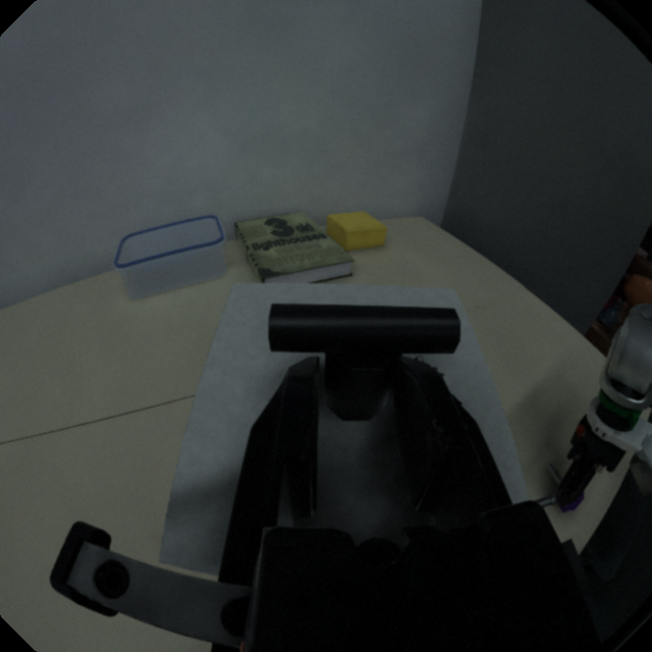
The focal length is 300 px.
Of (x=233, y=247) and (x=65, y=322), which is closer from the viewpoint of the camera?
(x=65, y=322)

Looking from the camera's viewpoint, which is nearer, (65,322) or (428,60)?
(65,322)

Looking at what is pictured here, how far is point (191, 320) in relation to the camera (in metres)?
0.42

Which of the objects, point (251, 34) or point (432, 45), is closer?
point (251, 34)

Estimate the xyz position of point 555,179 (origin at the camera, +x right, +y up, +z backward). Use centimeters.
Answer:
(62.0, 39.4, -57.6)

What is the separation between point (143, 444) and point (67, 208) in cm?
53.5

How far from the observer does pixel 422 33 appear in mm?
455

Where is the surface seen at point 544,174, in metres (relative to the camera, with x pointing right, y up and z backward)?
(0.594, 0.411, -0.592)

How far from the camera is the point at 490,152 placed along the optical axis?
2.198ft

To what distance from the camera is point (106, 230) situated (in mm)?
511

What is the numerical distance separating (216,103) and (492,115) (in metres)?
0.71

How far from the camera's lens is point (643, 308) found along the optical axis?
0.17 meters

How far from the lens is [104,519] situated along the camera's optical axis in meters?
0.20

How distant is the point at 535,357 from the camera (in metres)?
0.41

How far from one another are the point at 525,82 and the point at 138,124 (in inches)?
36.68

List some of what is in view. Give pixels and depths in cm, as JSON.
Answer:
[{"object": "clear plastic box", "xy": [169, 239], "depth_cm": 47.0}, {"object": "yellow box", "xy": [352, 237], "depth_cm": 58.8}, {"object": "book", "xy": [292, 260], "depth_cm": 50.1}]

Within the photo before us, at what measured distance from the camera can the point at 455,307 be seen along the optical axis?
0.14m

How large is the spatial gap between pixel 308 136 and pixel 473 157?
0.50m
